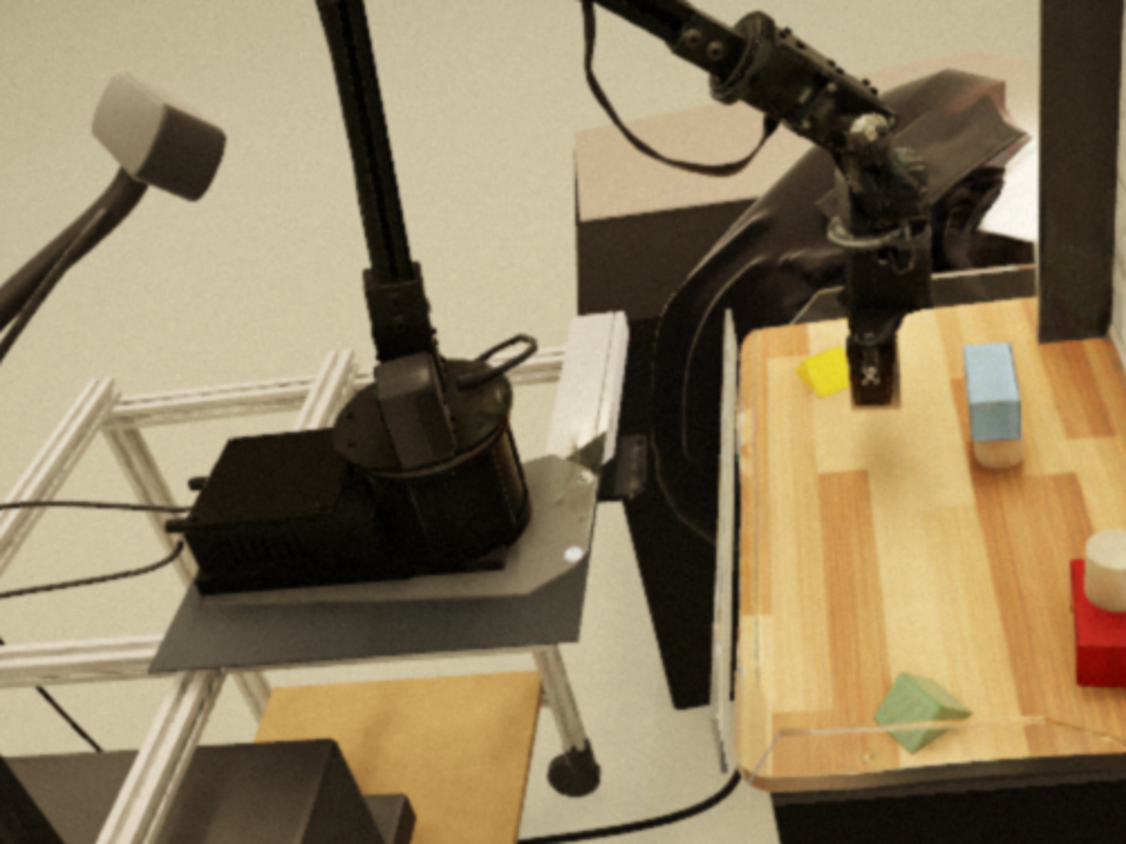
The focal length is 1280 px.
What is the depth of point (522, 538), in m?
0.76
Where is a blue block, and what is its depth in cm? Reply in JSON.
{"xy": [988, 392], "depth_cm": 73.1}
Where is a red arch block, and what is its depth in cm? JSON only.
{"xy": [1109, 648], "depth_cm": 60.5}
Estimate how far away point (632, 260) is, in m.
1.16
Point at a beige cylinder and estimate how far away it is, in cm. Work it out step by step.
Position in the image: (1109, 563)
Opposite edges: (1114, 611), (1119, 528)
Span in pixels = √((1119 - 1114)² + (611 - 528)²) = 83 px
Actual span ≈ 4.0 cm
Depth = focal length · actual span / span in pixels = 1280 · 4.0 / 83 = 61.7 cm
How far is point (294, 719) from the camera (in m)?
1.22
